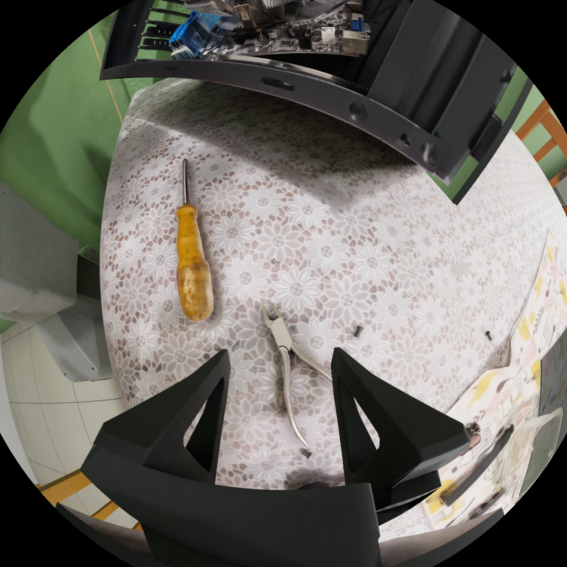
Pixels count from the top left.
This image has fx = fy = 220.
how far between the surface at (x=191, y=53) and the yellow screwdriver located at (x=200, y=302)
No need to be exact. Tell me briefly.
Around 22 cm.

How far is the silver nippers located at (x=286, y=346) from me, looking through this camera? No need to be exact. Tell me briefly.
Around 14 cm.

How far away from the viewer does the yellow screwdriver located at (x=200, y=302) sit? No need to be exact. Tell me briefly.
Approximately 13 cm.

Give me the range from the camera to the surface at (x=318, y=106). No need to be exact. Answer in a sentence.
That's 7 cm.

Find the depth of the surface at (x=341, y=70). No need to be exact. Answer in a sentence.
It's roughly 17 cm from the lens.

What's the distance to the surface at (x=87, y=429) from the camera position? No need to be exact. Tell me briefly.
Looks like 70 cm.

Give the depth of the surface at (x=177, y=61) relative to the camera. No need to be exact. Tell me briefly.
About 8 cm from the camera.

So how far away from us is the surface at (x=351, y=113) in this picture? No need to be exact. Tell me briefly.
Close to 7 cm.

